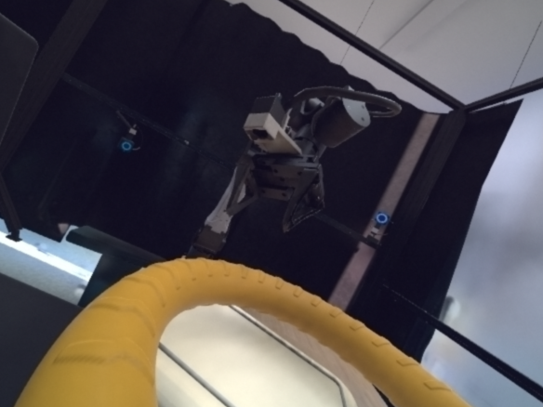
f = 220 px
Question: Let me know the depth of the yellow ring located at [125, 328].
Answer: 8.4 cm

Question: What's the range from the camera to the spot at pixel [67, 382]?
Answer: 6.2 cm

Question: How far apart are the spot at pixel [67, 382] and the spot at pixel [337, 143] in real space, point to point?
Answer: 33.6 cm

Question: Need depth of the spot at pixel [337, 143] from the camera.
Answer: 32.4 cm

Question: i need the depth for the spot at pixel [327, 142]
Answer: 32.2 cm

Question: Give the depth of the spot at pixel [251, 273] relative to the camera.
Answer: 23.7 cm

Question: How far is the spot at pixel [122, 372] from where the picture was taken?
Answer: 6.9 cm

